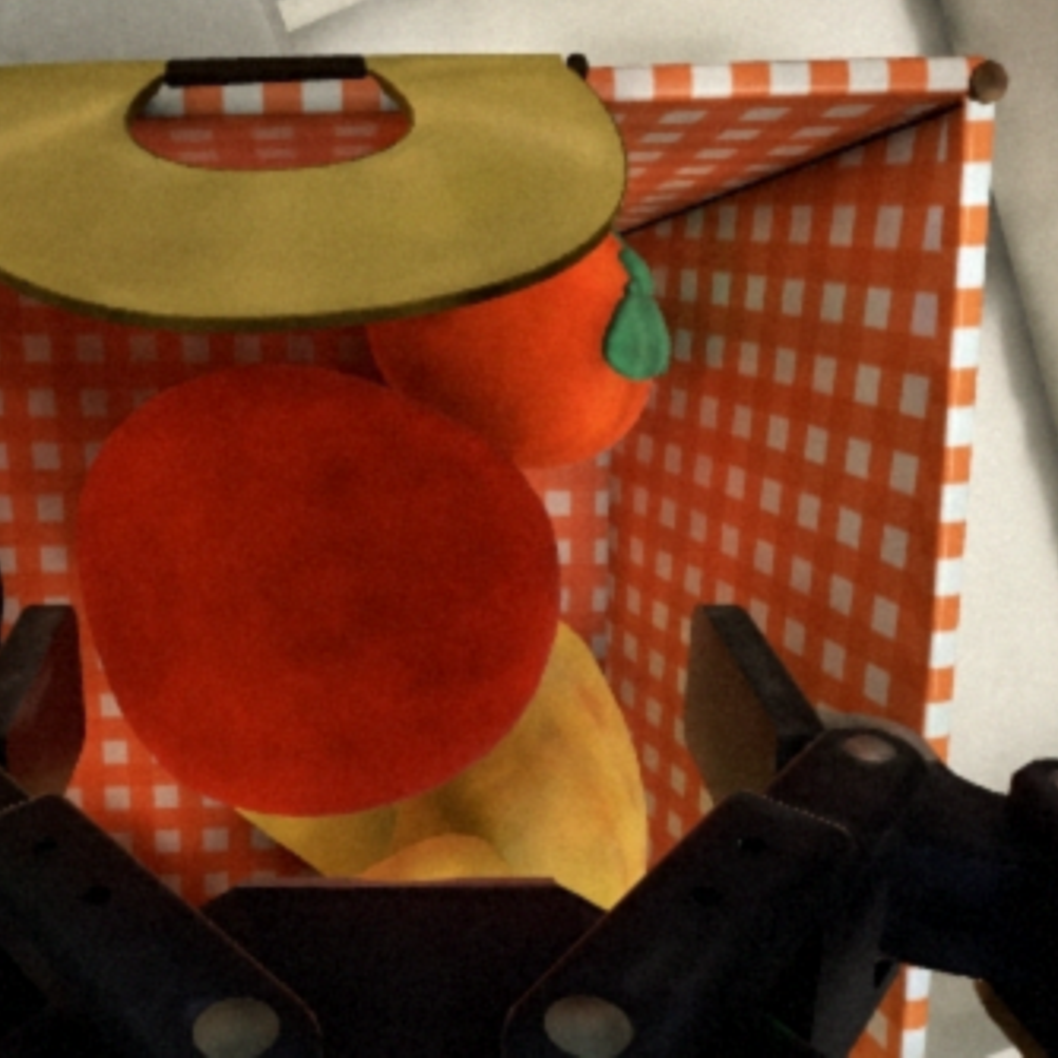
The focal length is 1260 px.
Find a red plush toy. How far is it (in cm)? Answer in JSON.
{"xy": [388, 612], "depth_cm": 17.7}
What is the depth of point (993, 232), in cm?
42.6
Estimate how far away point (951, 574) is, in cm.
17.3
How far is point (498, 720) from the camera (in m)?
0.20
